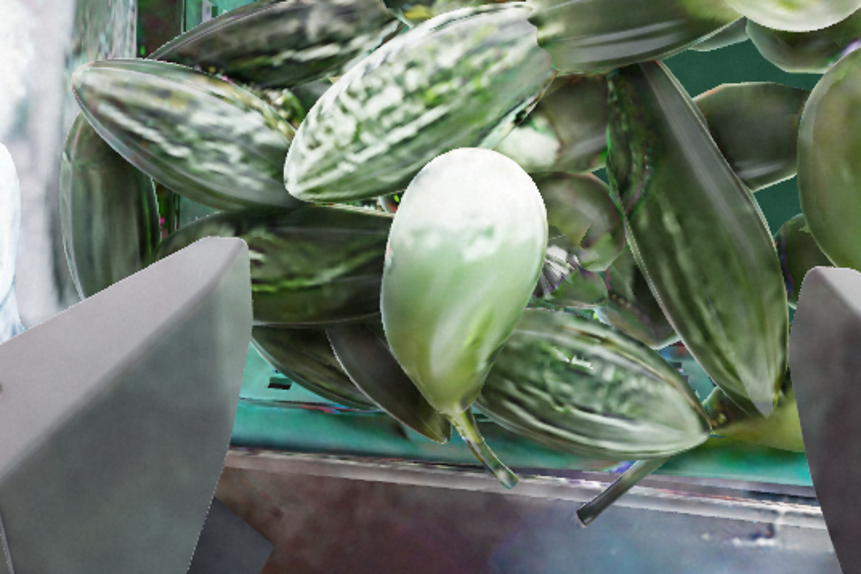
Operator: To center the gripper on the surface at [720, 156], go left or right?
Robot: right
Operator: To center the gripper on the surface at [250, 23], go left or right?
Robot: left
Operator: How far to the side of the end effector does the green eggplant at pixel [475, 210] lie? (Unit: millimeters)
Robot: 4 mm left
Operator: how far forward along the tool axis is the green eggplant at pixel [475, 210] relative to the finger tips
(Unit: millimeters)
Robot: 137 mm
